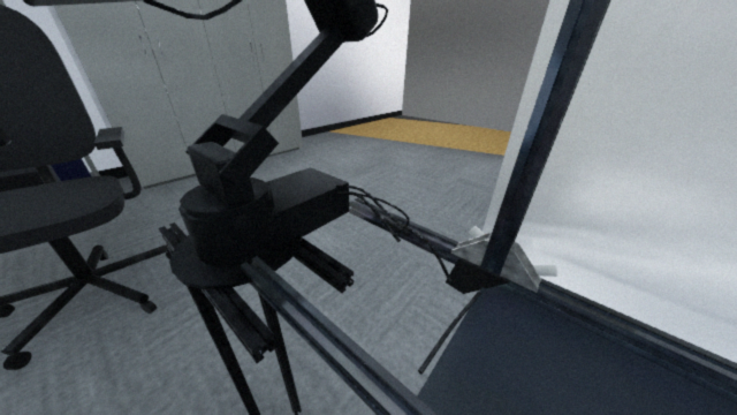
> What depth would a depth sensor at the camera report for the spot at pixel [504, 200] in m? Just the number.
0.230
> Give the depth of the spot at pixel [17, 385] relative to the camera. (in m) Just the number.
0.839
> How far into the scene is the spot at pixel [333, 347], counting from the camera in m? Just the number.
0.194
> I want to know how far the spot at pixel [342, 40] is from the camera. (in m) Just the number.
0.309
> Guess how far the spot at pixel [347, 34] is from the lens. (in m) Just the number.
0.313
